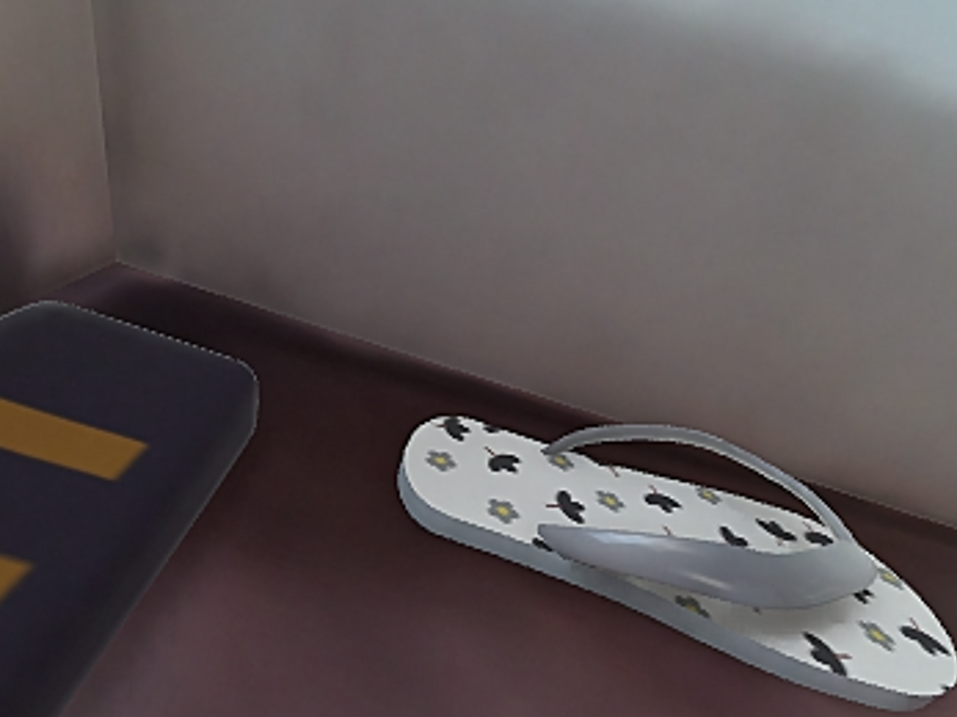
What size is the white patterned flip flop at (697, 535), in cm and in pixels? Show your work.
Real span ≈ 24.1 cm
Edge pixels: (425, 422), (951, 641)
Span in the image = √((951 − 425)² + (641 − 422)²) = 570 px
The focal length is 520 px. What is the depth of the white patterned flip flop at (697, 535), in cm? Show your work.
Depth = focal length × real span ÷ span in the image = 520 × 24.1 ÷ 570 = 22.0 cm
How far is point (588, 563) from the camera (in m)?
0.188
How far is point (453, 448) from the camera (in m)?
0.231
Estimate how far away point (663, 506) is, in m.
0.240
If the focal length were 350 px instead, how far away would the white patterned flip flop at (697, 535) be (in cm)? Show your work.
Depth = focal length × real span ÷ span in the image = 350 × 24.1 ÷ 570 = 14.8 cm
